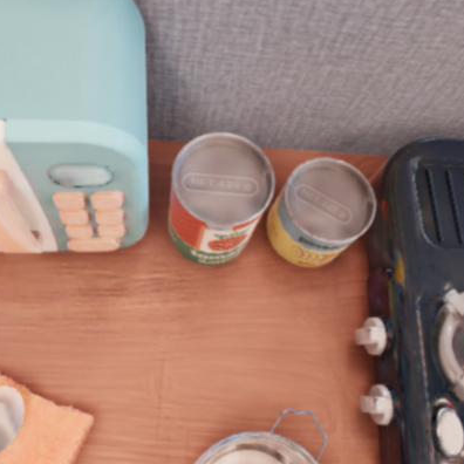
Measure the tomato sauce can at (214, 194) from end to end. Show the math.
Real span ~ 9.6 cm
Edges: (184, 256), (243, 138)
Span in pixels = sqrt((243 - 184)**2 + (256 - 138)**2) = 132 px
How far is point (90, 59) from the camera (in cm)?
23.5
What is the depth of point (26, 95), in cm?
22.5
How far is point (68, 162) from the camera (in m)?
0.24
